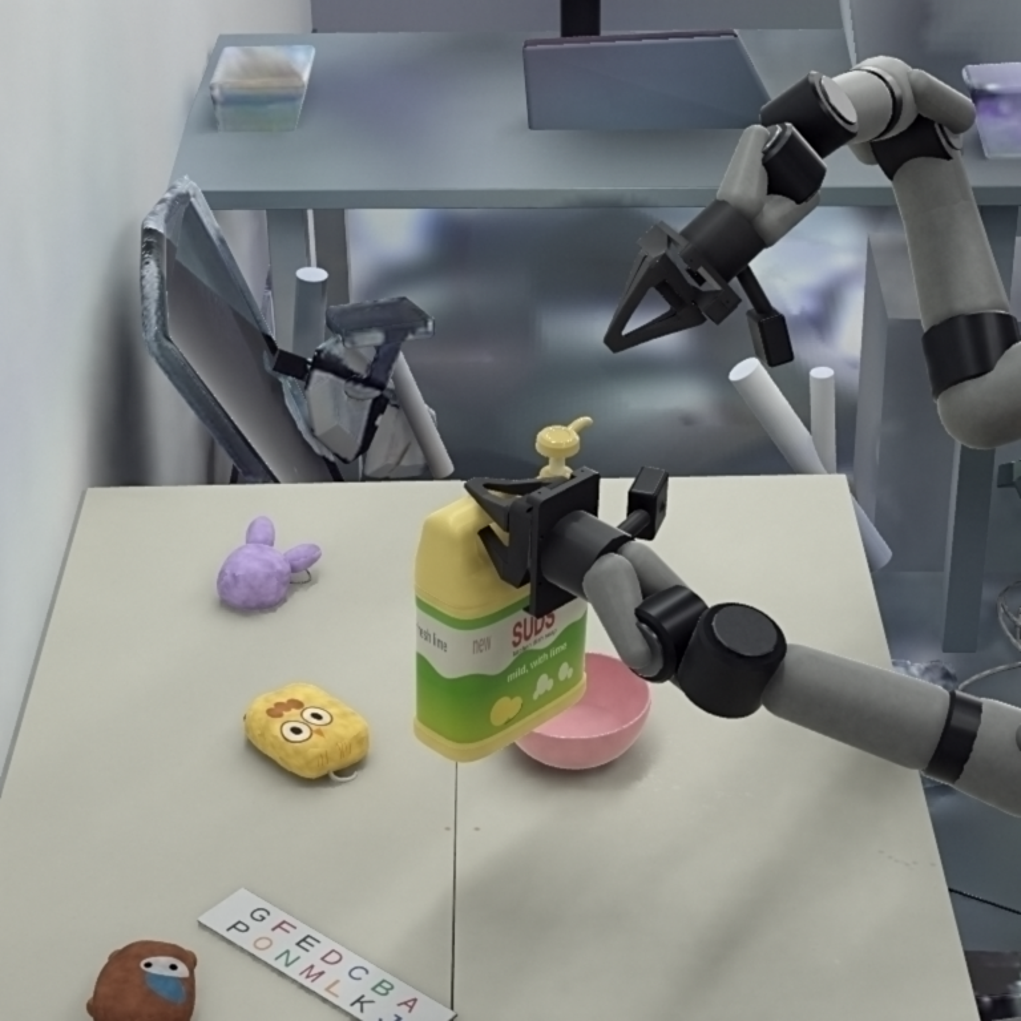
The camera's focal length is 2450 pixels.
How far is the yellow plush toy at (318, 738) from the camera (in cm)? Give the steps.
Real span ≈ 10.7 cm
Edge pixels: (255, 699), (356, 761)
Span in the image = sqrt((356 - 255)^2 + (761 - 699)^2) = 119 px
Distance from the camera = focal length * real span / span in the image = 2450 * 10.7 / 119 = 220.3 cm
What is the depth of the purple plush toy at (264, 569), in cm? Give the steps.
Real span ≈ 6.4 cm
Edge pixels: (232, 551), (290, 584)
Span in the image = sqrt((290 - 232)^2 + (584 - 551)^2) = 67 px
Distance from the camera = focal length * real span / span in the image = 2450 * 6.4 / 67 = 234.0 cm
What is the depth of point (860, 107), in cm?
203.6
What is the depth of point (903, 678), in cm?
168.5
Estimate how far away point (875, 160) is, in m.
2.256
